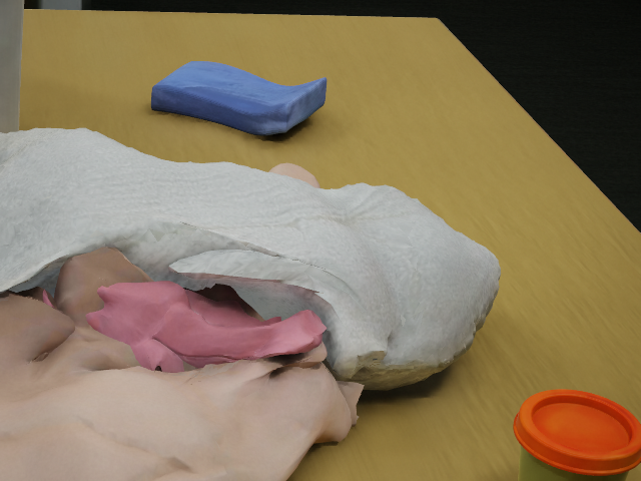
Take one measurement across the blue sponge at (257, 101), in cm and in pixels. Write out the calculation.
True span ≈ 11.3 cm
Endpoints: (152, 87), (317, 110)
Span in pixels = sqrt((317 - 152)^2 + (110 - 87)^2) = 167 px
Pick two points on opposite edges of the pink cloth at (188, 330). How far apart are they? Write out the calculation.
True span ≈ 8.9 cm
Endpoints: (93, 311), (296, 353)
Span in pixels = sqrt((296 - 93)^2 + (353 - 311)^2) = 207 px
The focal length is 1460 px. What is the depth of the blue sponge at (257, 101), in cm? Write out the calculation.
Distance from the camera = focal length * true span / span in pixels = 1460 * 11.3 / 167 = 98.8 cm
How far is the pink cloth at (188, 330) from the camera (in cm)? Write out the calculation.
Distance from the camera = focal length * true span / span in pixels = 1460 * 8.9 / 207 = 62.8 cm
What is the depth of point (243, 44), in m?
1.143
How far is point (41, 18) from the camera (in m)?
1.155
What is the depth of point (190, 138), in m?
0.958
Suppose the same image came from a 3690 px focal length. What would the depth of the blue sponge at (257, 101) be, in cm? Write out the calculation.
Distance from the camera = focal length * true span / span in pixels = 3690 * 11.3 / 167 = 249.7 cm
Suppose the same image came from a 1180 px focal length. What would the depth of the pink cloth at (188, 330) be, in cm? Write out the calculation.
Distance from the camera = focal length * true span / span in pixels = 1180 * 8.9 / 207 = 50.7 cm
